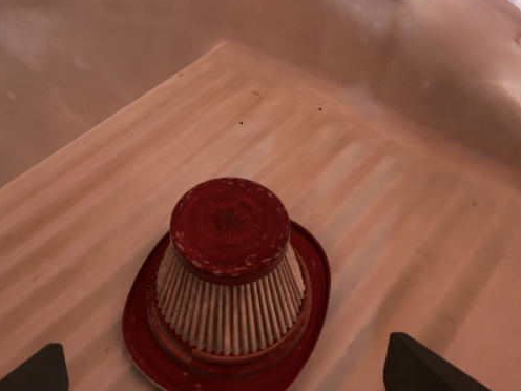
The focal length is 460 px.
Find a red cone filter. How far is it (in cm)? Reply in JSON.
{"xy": [223, 256], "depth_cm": 17.0}
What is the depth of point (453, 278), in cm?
23.5
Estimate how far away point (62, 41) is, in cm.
44.5
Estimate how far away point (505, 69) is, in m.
0.287
